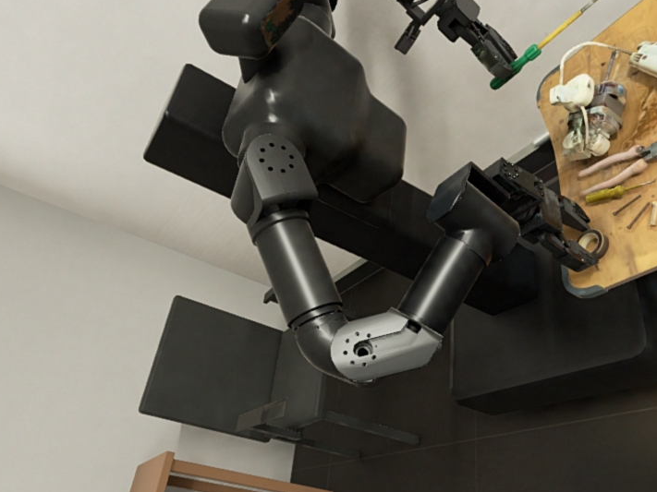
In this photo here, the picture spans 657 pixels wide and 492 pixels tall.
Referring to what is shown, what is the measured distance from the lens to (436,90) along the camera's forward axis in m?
1.674

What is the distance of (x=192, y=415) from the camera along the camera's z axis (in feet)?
6.144

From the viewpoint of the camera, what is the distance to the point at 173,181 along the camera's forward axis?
7.504 ft

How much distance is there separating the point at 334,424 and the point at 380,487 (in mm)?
505

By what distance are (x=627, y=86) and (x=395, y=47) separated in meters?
0.455

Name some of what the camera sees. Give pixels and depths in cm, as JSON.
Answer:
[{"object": "motor assembly", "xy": [586, 98], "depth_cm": 93.0}, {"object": "pink handled pliers", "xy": [655, 153], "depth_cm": 84.7}, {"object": "green handled screwdriver", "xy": [494, 82], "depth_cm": 102.2}]

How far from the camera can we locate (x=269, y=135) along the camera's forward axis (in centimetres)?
76.4

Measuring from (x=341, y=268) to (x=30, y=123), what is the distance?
1.498 metres

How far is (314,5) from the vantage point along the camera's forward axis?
3.254 feet

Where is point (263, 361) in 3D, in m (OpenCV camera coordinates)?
(-0.258, 0.466, 2.110)

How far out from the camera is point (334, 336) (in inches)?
25.78

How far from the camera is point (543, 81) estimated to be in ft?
3.957

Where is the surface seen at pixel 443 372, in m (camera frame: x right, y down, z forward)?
(0.424, 0.467, 1.897)

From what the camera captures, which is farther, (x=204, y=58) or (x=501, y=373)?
(x=204, y=58)

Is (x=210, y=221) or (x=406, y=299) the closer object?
(x=406, y=299)

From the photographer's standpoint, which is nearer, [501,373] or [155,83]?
[501,373]

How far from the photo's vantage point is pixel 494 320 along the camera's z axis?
1393 millimetres

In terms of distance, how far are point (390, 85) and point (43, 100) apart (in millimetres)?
1275
